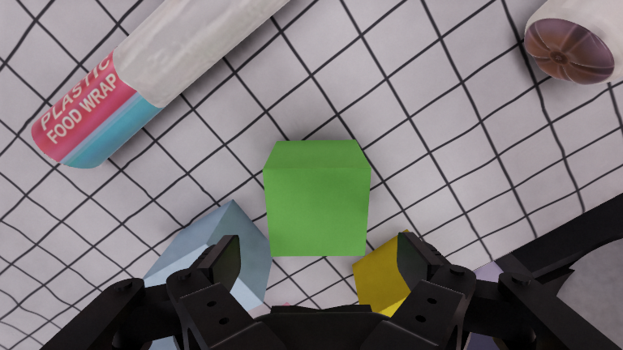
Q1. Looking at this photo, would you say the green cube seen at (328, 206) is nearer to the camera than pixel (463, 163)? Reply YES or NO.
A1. YES

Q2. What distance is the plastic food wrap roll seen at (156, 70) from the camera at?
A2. 7 in, roughly.

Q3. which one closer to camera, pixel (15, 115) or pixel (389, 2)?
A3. Pixel (389, 2) sits closer.

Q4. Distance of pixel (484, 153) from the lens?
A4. About 9 in.

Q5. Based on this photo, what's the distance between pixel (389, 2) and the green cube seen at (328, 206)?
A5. About 6 in.

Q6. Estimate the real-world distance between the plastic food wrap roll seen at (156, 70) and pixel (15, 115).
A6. Somewhere around 6 in.

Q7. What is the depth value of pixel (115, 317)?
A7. Close to 3 in.

